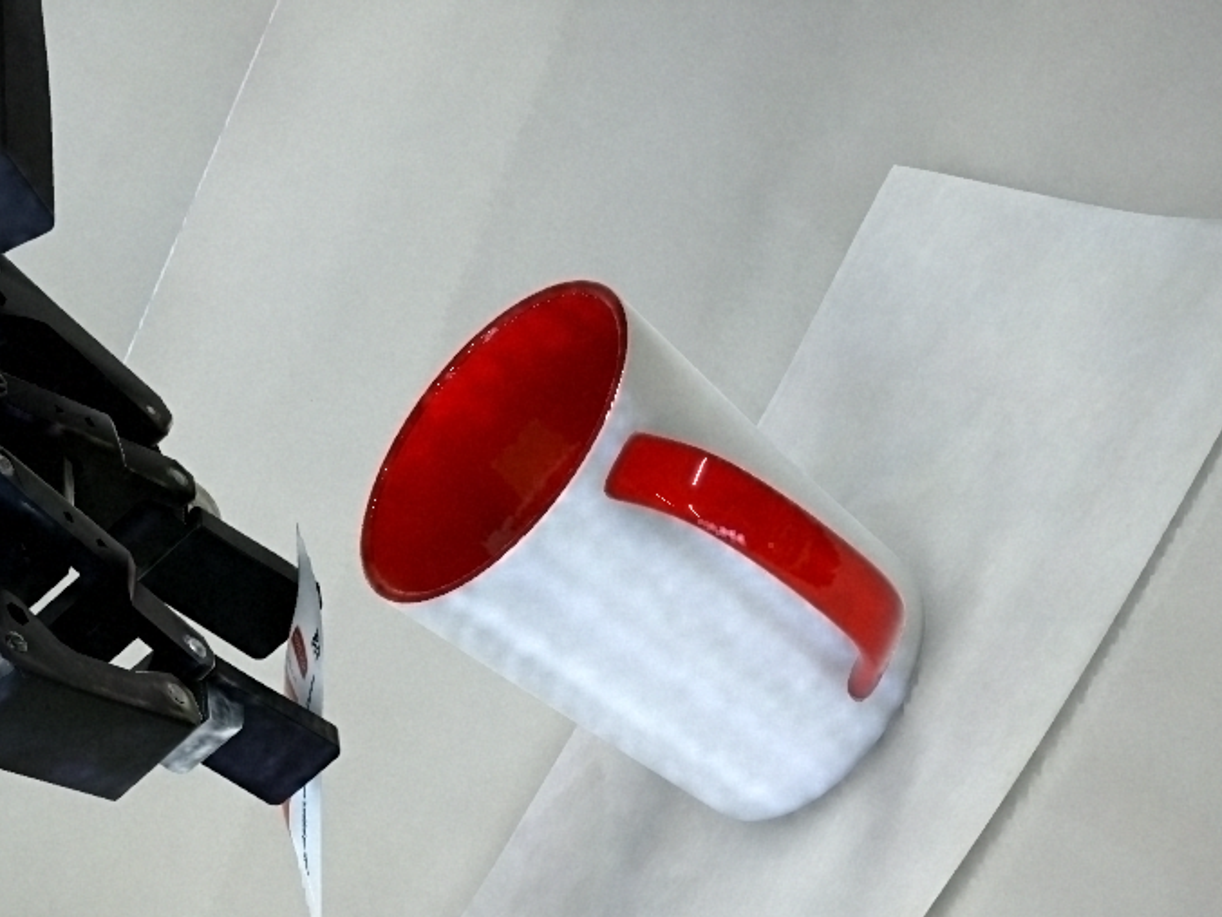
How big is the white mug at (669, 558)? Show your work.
True size ≈ 13.6 cm
Opposite edges: (423, 394), (896, 710)
Apparent size = sqrt((896 - 423)^2 + (710 - 394)^2) = 569 px
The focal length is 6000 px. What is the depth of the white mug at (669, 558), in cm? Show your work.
Distance = focal length * true size / apparent size = 6000 * 13.6 / 569 = 143.4 cm
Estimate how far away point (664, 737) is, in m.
1.40
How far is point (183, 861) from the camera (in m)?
1.65
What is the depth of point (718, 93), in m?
1.66
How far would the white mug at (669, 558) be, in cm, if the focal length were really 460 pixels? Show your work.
Distance = focal length * true size / apparent size = 460 * 13.6 / 569 = 11.0 cm
